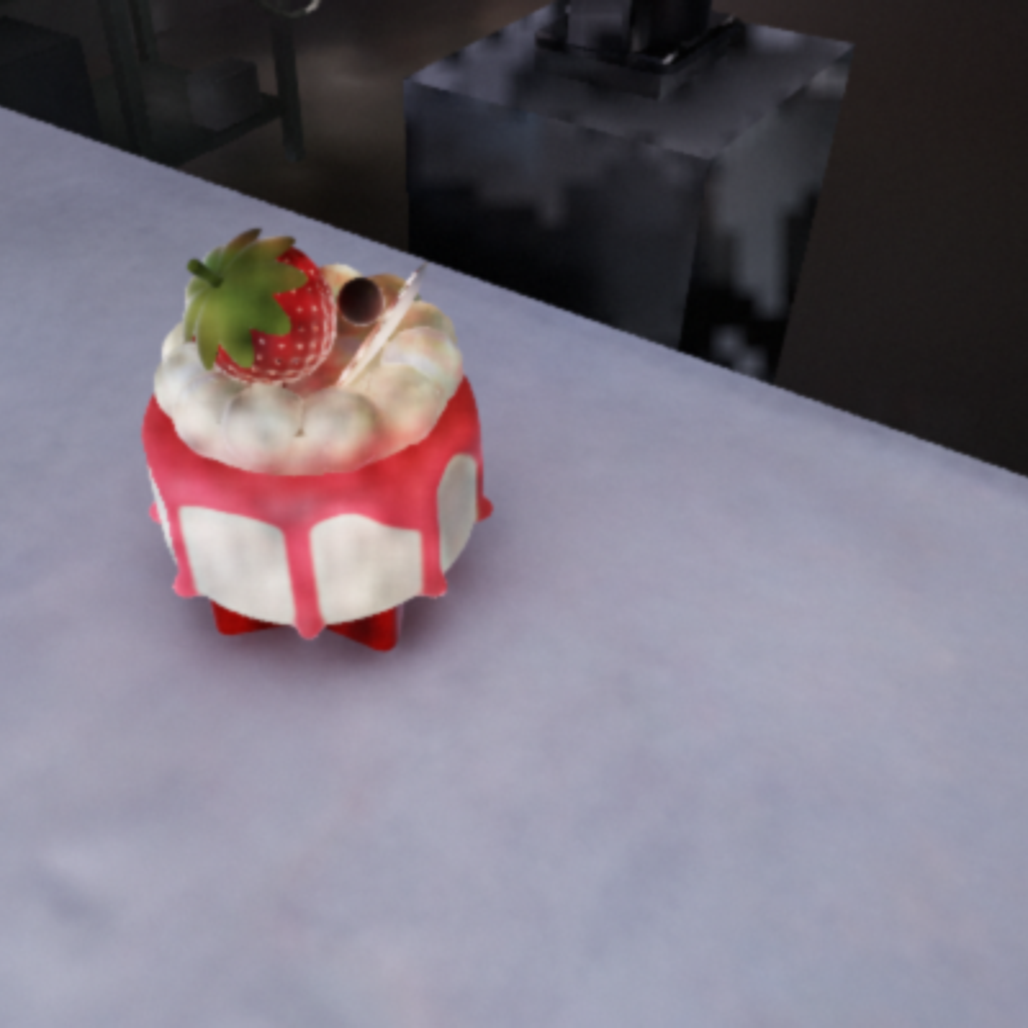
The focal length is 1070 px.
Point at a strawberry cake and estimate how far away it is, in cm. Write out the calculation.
Position in the image: (348, 451)
Edges: (279, 236), (338, 621)
Size in pixels = sqrt((338 - 279)**2 + (621 - 236)**2) = 389 px
True size ~ 6.9 cm
Depth = focal length * true size / size in pixels = 1070 * 6.9 / 389 = 19.0 cm
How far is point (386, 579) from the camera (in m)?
0.196
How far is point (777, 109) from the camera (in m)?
0.417
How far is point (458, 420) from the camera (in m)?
0.196
